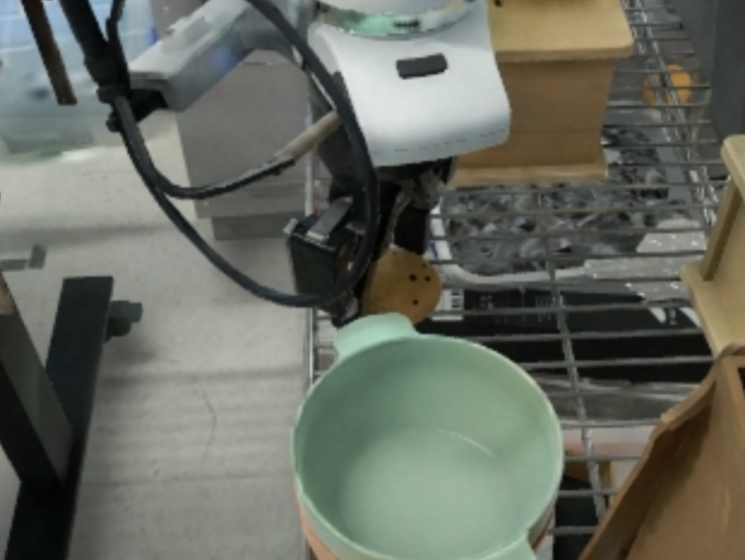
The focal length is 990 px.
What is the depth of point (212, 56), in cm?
46.4
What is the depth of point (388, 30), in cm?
41.0
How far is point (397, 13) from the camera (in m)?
0.403
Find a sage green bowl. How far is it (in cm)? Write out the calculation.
Pixel: (428, 486)
Edge pixels: (295, 417), (554, 503)
Span in the image = sqrt((554 - 295)^2 + (503 - 417)^2) = 273 px
Physical span ≈ 12.0 cm
Depth = focal length * physical span / span in the image = 990 * 12.0 / 273 = 43.5 cm
